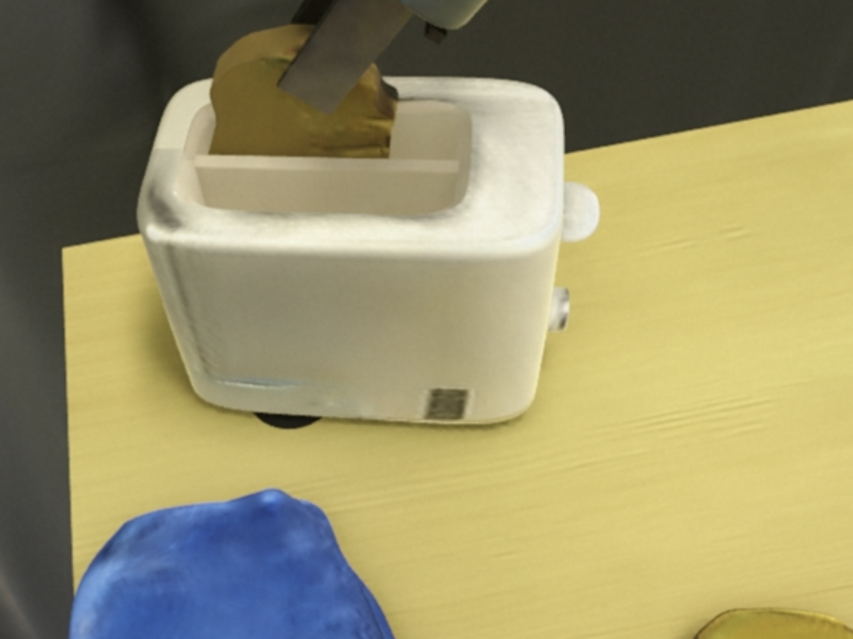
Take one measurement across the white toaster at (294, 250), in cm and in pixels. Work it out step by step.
Physical span ≈ 20.9 cm
Opposite edges: (145, 250), (558, 250)
Apparent span = 558 − 145 = 413 px
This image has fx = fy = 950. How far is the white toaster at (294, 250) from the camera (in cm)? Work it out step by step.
Depth = focal length × physical span ÷ apparent span = 950 × 20.9 ÷ 413 = 48.1 cm
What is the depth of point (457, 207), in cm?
46.8
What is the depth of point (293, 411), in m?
0.599
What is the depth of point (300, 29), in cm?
46.6
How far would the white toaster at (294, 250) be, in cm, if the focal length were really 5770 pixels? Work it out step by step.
Depth = focal length × physical span ÷ apparent span = 5770 × 20.9 ÷ 413 = 292.0 cm
